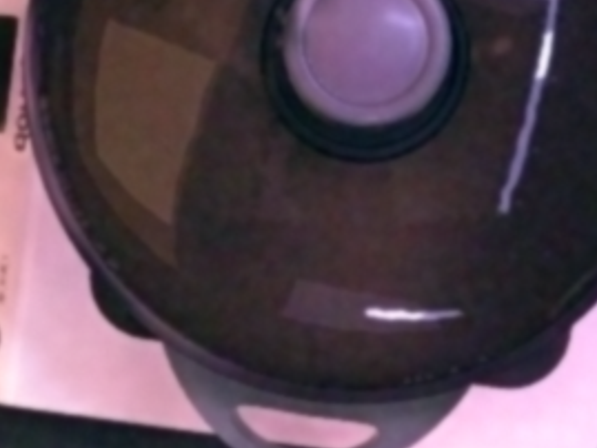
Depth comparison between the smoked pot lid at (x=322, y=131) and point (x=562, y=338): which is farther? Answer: Point (x=562, y=338), I'd say.
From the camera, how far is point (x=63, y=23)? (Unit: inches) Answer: Close to 7.9 inches.
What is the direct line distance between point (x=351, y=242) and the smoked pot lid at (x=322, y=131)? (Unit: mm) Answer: About 19 millimeters apart.
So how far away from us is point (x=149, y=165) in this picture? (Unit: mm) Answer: Somewhere near 196 millimeters.
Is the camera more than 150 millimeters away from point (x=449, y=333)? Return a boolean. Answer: true
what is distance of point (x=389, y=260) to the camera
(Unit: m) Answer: Looks like 0.193 meters.
